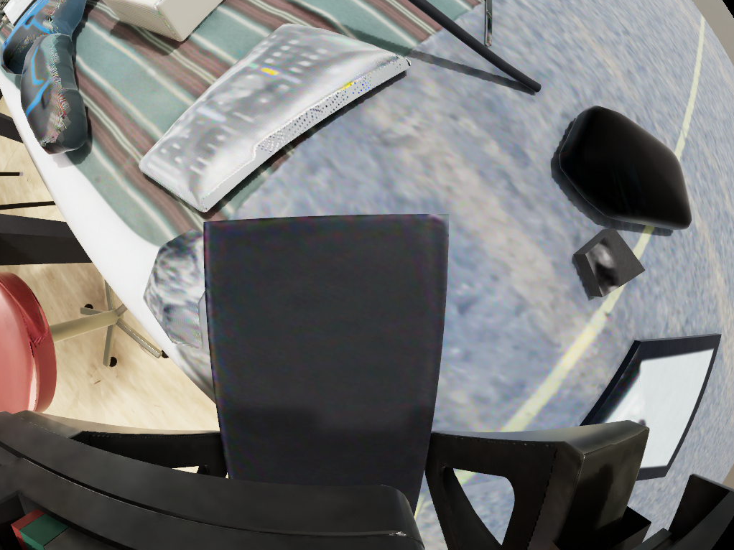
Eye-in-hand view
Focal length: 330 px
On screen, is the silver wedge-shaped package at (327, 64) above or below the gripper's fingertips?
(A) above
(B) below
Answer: (A)
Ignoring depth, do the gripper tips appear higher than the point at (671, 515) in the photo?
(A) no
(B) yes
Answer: (B)
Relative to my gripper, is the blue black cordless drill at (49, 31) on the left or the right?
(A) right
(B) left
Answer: (B)
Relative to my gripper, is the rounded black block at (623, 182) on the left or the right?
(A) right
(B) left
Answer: (A)
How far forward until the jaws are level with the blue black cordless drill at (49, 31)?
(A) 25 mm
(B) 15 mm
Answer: (A)
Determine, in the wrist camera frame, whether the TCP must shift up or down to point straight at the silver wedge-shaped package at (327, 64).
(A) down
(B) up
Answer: (B)
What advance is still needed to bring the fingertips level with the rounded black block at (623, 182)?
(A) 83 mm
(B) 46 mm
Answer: (B)
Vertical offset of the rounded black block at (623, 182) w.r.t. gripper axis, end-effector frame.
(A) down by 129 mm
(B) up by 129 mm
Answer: (B)
